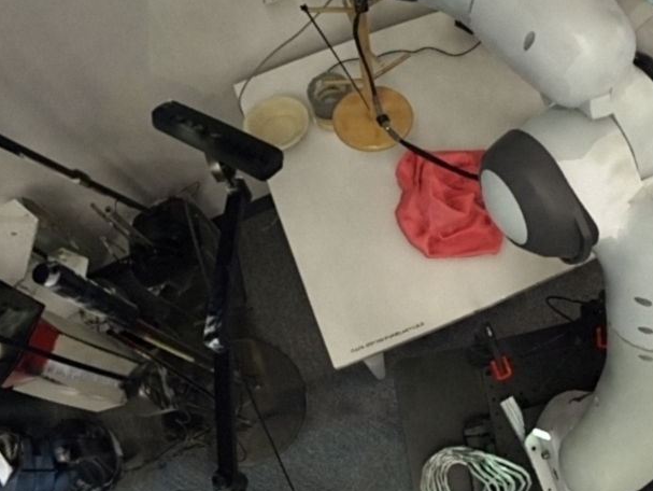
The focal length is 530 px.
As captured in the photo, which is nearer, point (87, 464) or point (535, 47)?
point (535, 47)

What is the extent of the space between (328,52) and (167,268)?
754mm

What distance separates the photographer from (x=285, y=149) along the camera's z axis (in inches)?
47.54

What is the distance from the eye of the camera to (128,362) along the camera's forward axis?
1396mm

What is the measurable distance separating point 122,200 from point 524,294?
1.325 meters

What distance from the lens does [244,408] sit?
5.549ft

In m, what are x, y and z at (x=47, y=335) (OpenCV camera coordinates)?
(-0.624, 0.203, 1.056)

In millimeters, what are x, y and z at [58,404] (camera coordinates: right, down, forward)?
(-1054, 628, 1828)

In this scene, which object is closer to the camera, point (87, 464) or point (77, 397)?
point (77, 397)

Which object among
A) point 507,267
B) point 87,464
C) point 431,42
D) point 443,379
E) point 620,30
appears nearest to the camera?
point 620,30

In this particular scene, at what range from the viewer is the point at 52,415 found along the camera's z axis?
1.815 meters

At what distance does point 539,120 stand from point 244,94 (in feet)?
3.337

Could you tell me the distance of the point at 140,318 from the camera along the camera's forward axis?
1909 millimetres

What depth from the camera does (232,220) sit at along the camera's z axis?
2.104 feet

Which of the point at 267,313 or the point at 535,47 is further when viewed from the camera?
the point at 267,313

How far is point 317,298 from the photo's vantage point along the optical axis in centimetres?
106.4

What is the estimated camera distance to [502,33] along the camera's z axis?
35.6 cm

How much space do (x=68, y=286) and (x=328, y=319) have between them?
545mm

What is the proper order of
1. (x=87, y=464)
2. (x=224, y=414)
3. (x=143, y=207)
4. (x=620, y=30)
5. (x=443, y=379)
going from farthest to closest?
(x=87, y=464) > (x=143, y=207) > (x=443, y=379) > (x=224, y=414) > (x=620, y=30)

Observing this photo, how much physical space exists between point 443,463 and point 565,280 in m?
1.121

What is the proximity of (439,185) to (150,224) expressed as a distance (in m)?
0.926

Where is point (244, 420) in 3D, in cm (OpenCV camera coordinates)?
(-22.7, 48.7, 140.1)

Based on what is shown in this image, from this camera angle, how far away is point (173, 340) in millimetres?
1020
